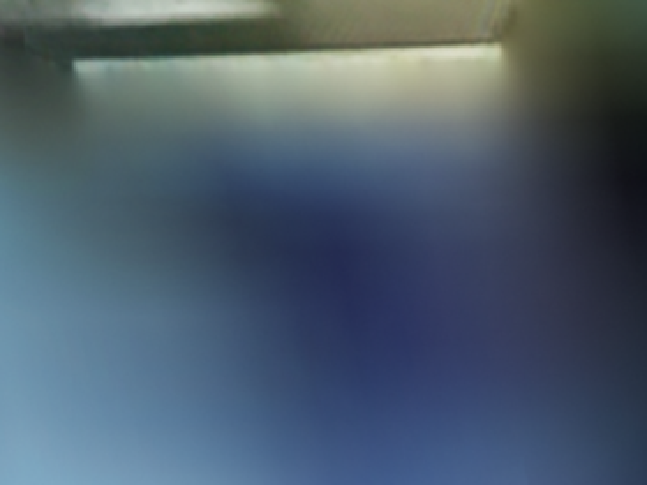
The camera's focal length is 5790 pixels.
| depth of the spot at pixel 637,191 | 3.19 m |
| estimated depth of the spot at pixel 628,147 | 3.18 m |
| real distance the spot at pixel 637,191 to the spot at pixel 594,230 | 0.04 m |
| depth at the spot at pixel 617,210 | 3.19 m |
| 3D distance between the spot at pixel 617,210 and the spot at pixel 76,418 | 0.36 m |
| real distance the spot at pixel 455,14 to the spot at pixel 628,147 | 0.12 m |
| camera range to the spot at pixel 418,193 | 3.22 m |
